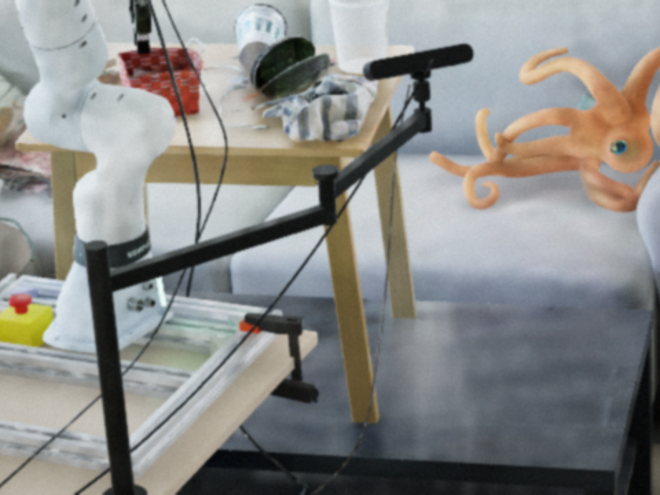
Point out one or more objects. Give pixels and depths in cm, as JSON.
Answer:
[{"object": "black oval container", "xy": [285, 68], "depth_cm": 429.0}, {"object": "striped cloth", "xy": [341, 117], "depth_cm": 402.6}]

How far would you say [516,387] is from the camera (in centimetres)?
431.2

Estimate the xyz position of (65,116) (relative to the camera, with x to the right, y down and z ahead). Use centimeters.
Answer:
(-41.0, -20.3, 372.4)

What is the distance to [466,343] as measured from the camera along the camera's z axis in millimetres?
4481

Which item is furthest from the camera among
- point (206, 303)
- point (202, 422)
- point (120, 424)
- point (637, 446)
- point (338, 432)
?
point (637, 446)

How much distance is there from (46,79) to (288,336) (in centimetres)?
55.5

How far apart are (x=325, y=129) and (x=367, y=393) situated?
1.632ft

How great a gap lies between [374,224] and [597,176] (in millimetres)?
472

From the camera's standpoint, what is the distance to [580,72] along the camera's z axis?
4968 millimetres

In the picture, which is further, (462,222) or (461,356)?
(462,222)

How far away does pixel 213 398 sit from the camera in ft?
12.070

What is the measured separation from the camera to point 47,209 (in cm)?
511.2

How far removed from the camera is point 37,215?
16.699 feet

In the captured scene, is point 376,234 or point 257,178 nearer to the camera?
point 257,178

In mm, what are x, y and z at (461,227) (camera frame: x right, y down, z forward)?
(270, -41, 4935)

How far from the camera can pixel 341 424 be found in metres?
4.231

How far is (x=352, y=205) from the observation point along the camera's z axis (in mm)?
5069

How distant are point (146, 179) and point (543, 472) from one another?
840 millimetres
